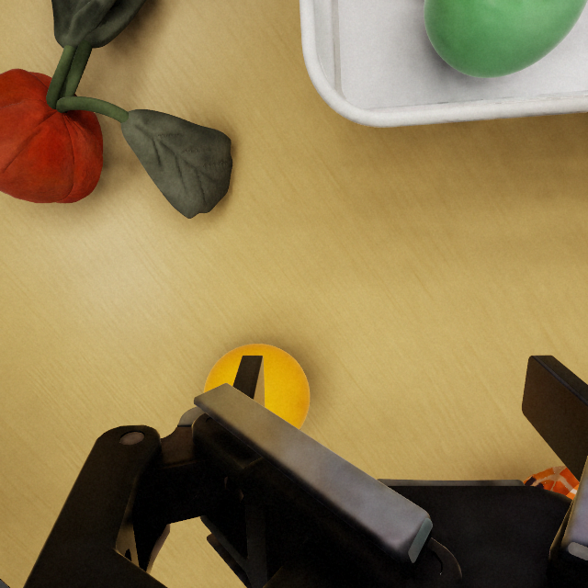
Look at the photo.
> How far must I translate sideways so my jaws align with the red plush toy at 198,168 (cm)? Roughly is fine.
Roughly 10 centimeters left.
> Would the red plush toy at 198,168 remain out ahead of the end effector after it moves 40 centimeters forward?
no
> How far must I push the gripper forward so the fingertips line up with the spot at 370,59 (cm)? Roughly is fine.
17 centimeters or so.
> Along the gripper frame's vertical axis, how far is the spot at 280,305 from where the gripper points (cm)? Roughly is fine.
It's 4 centimeters down in the gripper's frame.
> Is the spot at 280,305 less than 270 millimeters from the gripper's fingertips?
yes
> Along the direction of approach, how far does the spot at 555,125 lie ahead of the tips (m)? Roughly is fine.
The spot at 555,125: 0.17 meters.
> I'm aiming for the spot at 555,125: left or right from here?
Right!
